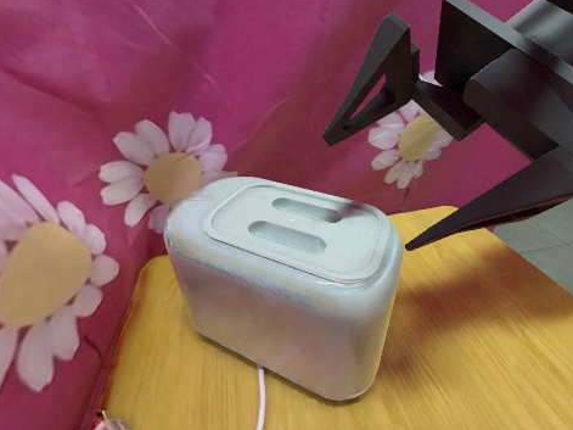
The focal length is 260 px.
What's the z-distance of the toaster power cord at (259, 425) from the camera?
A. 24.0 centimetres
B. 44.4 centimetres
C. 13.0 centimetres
A.
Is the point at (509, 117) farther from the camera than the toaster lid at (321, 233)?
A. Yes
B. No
B.
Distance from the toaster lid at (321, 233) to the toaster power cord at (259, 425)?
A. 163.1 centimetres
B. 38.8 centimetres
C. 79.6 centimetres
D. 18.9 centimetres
D.
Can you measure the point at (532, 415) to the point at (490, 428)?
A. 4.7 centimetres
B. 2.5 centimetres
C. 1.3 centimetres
A.
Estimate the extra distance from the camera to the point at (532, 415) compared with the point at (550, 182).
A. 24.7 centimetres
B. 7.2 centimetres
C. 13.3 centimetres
C.
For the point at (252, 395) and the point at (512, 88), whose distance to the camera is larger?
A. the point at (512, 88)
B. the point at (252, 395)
B.
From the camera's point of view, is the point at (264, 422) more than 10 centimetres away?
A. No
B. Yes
B.
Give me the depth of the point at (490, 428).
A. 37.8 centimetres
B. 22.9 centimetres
B.
